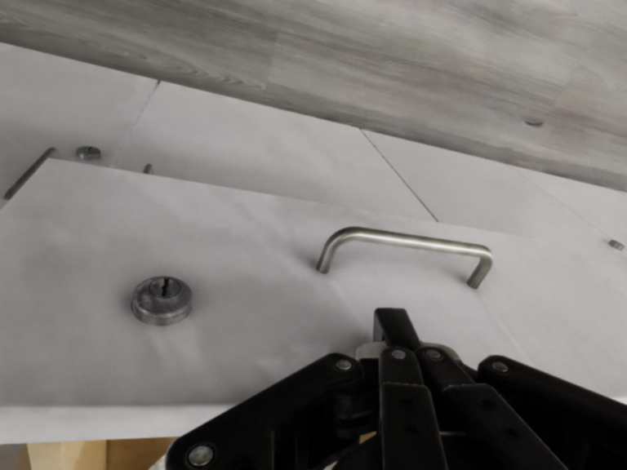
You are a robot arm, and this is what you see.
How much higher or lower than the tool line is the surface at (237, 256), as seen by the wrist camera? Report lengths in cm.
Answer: 2.3 centimeters up
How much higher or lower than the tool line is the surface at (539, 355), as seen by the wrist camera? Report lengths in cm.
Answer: 2.9 centimeters down
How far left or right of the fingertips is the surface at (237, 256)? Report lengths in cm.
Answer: 7.3 centimeters to the left
